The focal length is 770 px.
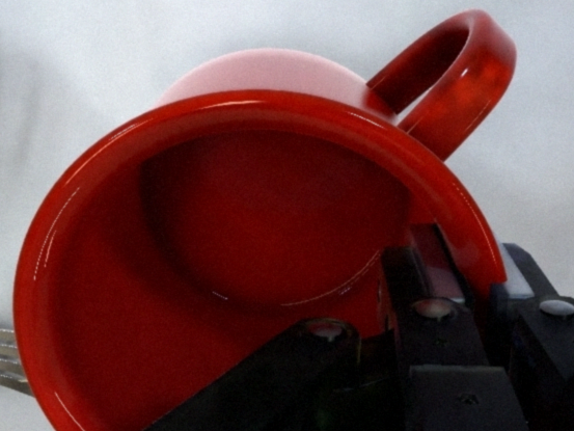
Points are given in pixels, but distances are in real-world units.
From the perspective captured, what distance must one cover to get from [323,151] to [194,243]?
4.6 cm

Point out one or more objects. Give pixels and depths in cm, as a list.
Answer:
- fork (12,383): 28.2 cm

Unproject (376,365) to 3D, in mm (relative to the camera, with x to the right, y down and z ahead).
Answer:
(14, 23, 120)

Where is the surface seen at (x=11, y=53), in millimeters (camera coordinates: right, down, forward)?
(-87, -51, 240)

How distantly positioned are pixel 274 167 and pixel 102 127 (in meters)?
0.069

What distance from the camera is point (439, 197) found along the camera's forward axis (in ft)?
0.429

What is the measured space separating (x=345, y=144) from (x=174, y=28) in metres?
0.124

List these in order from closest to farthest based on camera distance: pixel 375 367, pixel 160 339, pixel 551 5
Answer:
pixel 375 367 < pixel 160 339 < pixel 551 5

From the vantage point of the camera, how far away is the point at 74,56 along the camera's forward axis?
240mm

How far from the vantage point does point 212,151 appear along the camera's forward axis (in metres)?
0.211

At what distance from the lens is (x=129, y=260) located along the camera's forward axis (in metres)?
0.195

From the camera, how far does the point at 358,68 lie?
0.240 metres

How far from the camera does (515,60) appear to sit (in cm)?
15.0

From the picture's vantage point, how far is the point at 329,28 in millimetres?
236

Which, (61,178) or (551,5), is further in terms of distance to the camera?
(551,5)

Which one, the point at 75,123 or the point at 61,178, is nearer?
the point at 61,178

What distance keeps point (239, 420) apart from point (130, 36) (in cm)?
16.6

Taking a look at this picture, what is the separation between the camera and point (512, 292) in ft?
0.434
